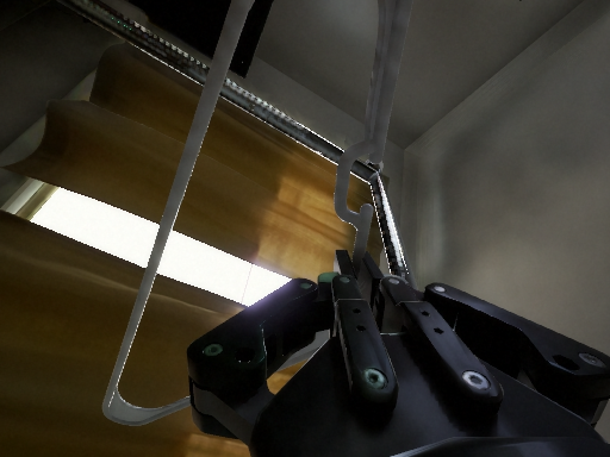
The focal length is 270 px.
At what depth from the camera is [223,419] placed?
0.075 m

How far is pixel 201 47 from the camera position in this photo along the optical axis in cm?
139.4

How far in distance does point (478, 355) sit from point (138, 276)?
1.158 metres

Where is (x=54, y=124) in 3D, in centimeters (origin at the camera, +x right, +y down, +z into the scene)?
(-96.4, -40.1, 104.3)

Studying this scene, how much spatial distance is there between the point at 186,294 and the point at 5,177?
811 mm

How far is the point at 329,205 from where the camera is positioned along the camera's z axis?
5.055 ft

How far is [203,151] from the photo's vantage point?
134.6cm

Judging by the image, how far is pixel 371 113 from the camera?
0.114 m

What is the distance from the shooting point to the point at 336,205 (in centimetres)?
13.5

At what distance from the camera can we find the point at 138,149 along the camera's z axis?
111.3 centimetres

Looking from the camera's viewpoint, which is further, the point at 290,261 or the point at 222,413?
the point at 290,261

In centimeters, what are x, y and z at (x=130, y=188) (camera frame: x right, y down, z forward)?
(-73.6, -16.8, 114.4)

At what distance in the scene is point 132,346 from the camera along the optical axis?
92.1cm

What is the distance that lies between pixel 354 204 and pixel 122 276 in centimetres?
118.1

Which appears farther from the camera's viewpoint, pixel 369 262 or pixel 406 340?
pixel 369 262

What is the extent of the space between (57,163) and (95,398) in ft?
2.888

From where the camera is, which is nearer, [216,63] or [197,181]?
[216,63]
